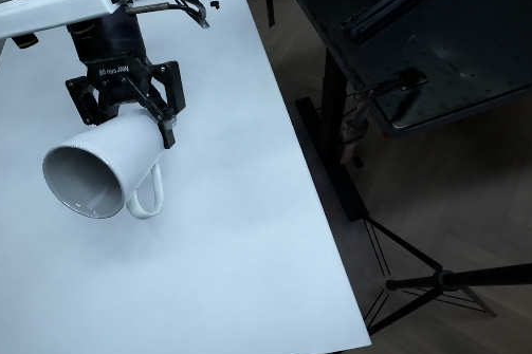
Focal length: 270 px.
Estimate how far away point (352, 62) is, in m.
0.442
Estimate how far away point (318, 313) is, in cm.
35.4
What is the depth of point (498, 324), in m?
0.836
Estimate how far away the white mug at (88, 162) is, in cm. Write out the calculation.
Physical span: about 12.4 cm
Edges: (43, 162), (159, 164)
Apparent span = sqrt((159 - 43)^2 + (164 - 162)^2) = 116 px
Depth = focal length * physical span / apparent span = 270 * 12.4 / 116 = 28.9 cm
